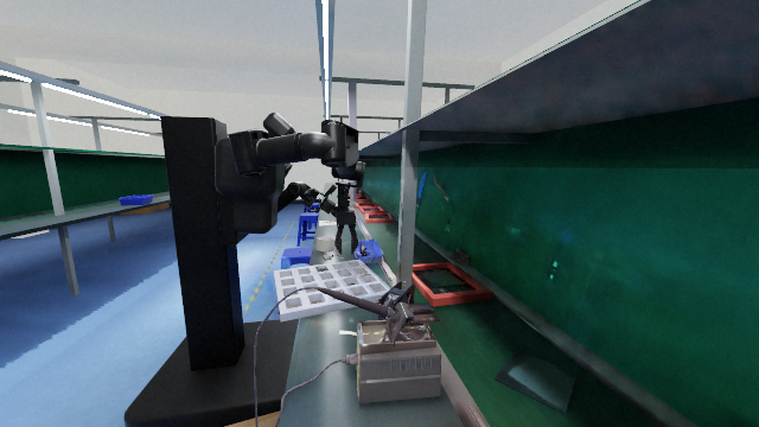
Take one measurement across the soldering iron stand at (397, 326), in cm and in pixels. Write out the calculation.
True size ≈ 8.5 cm
Edge pixels: (396, 305), (400, 350)
Size in pixels = √((400 − 396)² + (350 − 305)²) = 45 px
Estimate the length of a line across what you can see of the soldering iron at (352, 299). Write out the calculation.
True size ≈ 15.1 cm
Edge pixels: (318, 288), (393, 314)
Size in pixels = √((393 − 318)² + (314 − 288)²) = 79 px
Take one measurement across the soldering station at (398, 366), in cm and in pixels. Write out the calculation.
True size ≈ 15.2 cm
Edge pixels: (357, 366), (440, 366)
Size in pixels = 440 − 357 = 83 px
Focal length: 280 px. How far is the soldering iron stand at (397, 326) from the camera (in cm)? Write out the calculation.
Depth = focal length × true size ÷ size in pixels = 280 × 8.5 ÷ 45 = 52.9 cm
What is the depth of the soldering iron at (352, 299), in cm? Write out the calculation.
Depth = focal length × true size ÷ size in pixels = 280 × 15.1 ÷ 79 = 53.5 cm
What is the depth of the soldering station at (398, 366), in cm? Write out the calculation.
Depth = focal length × true size ÷ size in pixels = 280 × 15.2 ÷ 83 = 51.3 cm
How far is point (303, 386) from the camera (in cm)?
54.2
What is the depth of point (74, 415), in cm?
130.7
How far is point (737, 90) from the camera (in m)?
0.393
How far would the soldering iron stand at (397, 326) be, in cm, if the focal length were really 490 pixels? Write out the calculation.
Depth = focal length × true size ÷ size in pixels = 490 × 8.5 ÷ 45 = 92.6 cm
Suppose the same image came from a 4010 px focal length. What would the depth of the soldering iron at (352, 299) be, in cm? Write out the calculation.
Depth = focal length × true size ÷ size in pixels = 4010 × 15.1 ÷ 79 = 766.5 cm
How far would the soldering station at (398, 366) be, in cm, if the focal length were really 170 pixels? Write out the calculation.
Depth = focal length × true size ÷ size in pixels = 170 × 15.2 ÷ 83 = 31.1 cm
